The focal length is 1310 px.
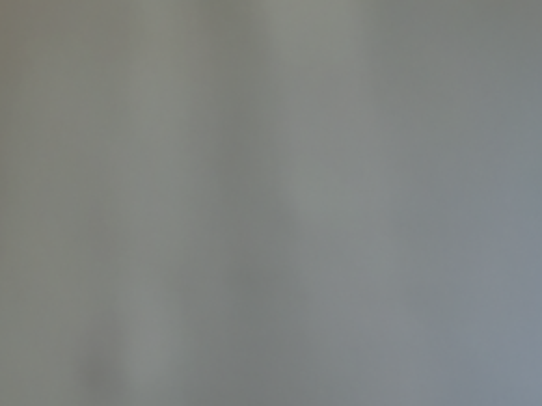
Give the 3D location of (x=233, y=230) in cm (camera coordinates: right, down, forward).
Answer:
(-0.6, 0.4, 22.0)

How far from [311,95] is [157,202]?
33 millimetres

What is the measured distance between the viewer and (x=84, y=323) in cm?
21.6

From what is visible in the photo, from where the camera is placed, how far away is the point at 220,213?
0.728 ft

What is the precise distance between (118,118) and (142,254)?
29mm

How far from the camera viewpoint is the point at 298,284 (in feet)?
0.695

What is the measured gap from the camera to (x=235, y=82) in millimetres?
236

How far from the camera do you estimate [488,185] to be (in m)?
0.215

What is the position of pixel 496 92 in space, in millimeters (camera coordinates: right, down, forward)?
(39, -19, 225)

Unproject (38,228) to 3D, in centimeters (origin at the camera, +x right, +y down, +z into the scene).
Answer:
(-4.0, 0.4, 22.7)

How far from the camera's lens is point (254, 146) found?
0.749ft

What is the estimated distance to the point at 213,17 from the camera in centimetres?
24.6

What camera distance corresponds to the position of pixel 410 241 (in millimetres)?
212

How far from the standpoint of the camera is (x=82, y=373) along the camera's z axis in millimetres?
211
